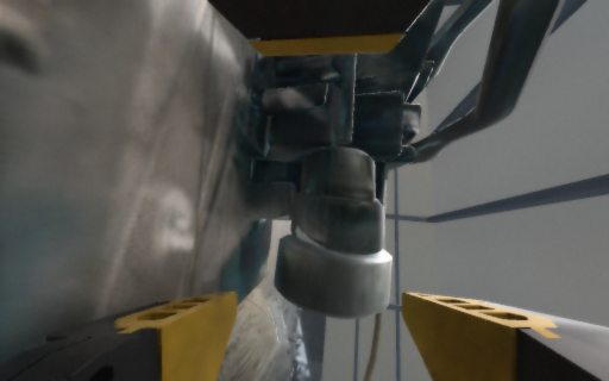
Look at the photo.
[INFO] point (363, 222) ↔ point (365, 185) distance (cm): 2
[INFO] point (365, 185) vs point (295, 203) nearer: point (365, 185)
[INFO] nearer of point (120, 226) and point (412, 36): point (120, 226)
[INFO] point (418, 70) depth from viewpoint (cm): 11
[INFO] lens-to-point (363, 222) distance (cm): 11
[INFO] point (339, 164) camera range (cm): 11
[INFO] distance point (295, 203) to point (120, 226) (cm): 9
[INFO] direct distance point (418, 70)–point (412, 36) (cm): 2
